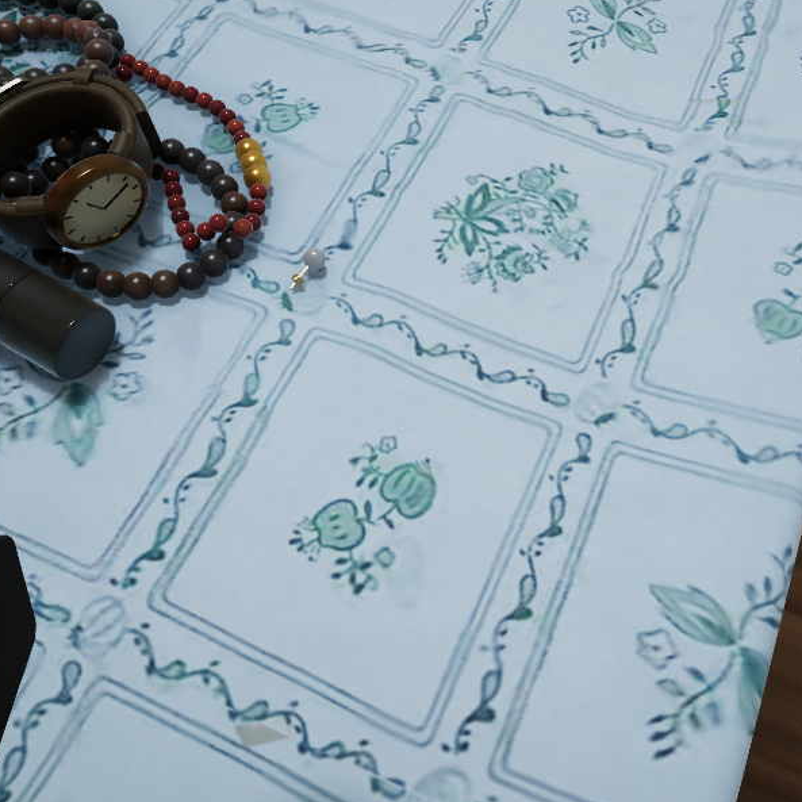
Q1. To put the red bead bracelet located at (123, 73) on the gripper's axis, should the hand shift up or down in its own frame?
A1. up

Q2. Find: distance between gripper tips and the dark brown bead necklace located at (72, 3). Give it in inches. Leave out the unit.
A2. 10.9

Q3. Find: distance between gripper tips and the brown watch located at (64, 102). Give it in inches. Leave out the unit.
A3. 8.4

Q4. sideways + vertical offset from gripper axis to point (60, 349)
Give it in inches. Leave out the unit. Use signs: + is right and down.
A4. (-3.7, 1.2)

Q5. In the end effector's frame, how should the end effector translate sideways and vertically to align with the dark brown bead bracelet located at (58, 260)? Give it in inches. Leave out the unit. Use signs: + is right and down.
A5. (-4.2, 0.8)

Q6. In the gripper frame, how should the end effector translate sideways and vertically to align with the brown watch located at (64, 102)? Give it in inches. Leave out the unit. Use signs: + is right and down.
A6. (-4.3, -0.7)

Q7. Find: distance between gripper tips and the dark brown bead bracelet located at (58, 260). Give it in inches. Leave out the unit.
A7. 7.5

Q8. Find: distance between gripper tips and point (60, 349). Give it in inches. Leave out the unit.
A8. 6.2

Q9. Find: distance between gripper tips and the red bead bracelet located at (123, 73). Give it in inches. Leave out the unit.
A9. 9.6

